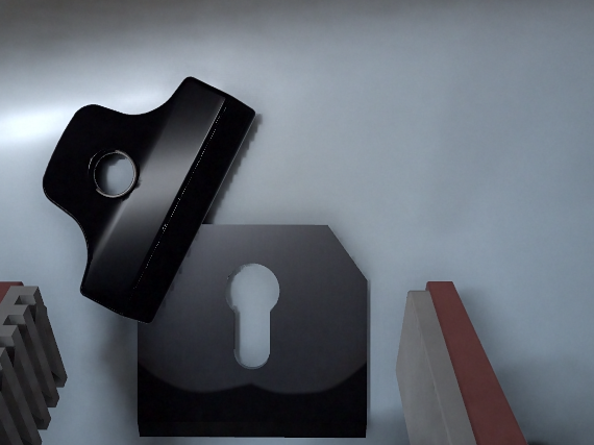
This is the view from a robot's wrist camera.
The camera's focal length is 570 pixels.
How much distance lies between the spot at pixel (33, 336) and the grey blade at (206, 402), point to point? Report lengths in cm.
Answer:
3.9 centimetres.
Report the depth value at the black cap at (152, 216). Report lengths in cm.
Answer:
10.3 centimetres.
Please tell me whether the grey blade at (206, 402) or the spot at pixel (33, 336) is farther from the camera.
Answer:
The grey blade at (206, 402).
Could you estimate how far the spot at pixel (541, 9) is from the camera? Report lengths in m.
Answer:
0.111 metres.
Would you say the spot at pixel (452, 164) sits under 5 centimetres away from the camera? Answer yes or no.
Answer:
No.
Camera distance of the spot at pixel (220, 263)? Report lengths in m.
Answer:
0.109 metres.
